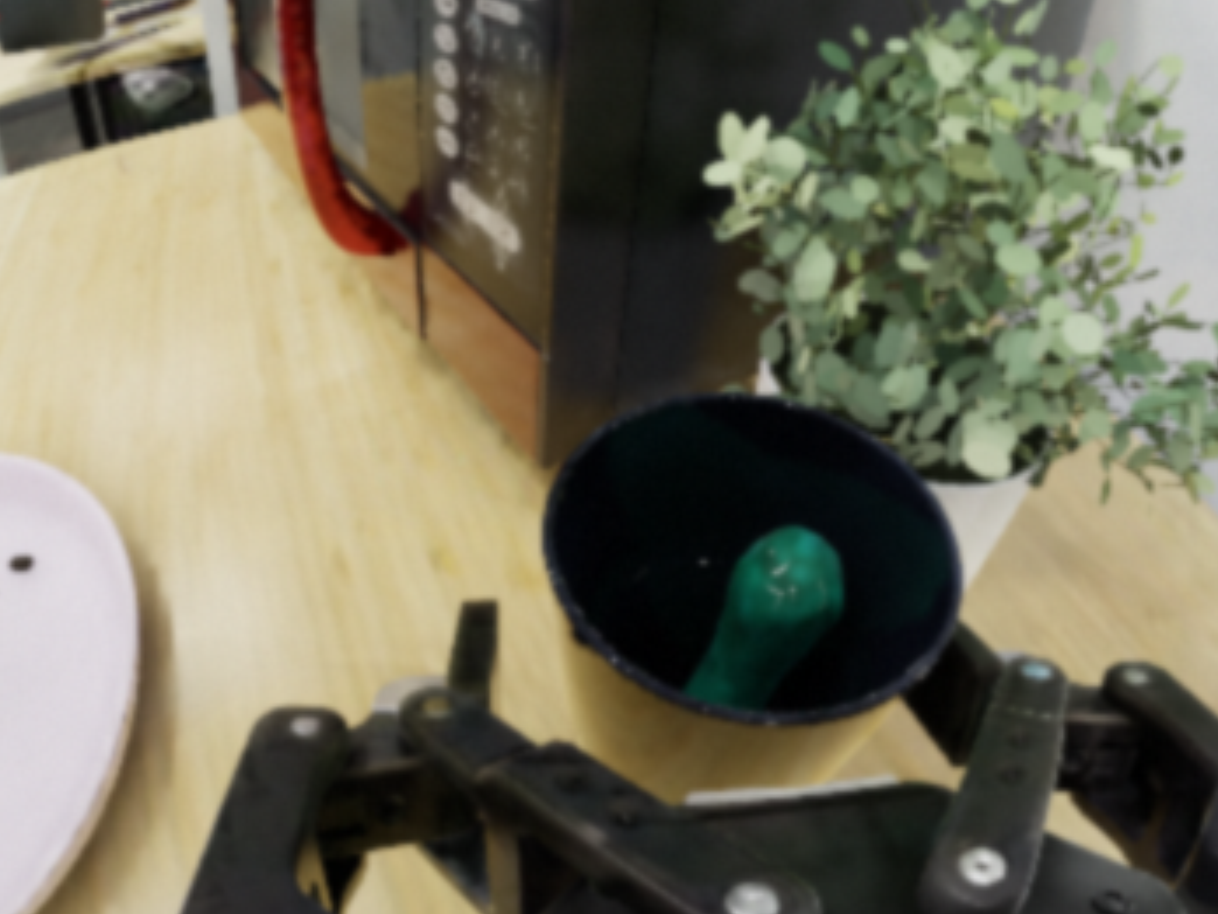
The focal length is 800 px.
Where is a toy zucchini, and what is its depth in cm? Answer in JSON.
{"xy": [768, 600], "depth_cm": 16.1}
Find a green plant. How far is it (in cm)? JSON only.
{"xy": [897, 372], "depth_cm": 16.7}
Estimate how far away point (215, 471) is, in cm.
32.4
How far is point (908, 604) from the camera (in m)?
0.150
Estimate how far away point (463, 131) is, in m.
0.259
